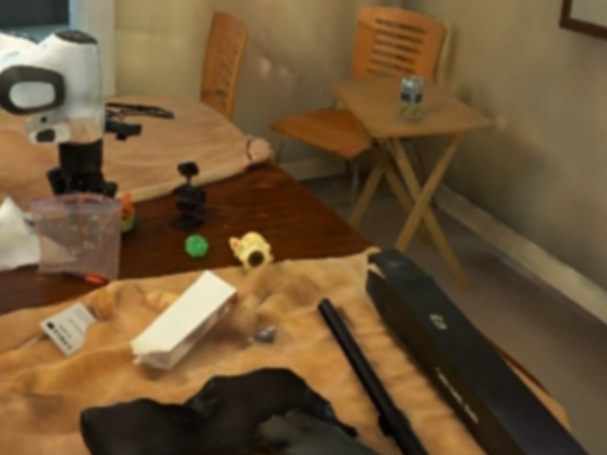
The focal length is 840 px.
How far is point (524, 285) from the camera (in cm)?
289.0
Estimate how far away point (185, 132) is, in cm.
205.6
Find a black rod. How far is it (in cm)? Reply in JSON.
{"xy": [391, 425], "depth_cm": 108.0}
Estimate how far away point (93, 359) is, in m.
1.16
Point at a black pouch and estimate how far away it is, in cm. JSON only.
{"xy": [155, 447], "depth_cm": 98.2}
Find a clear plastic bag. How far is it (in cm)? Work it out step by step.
Pixel: (80, 246)
Endpoints: (39, 238), (120, 238)
Size in the image = 120 - 39 = 81 px
Real size: about 13.2 cm
Depth = focal length * real size / size in the image = 840 * 13.2 / 81 = 136.9 cm
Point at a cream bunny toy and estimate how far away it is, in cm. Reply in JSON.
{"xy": [252, 249], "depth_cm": 142.9}
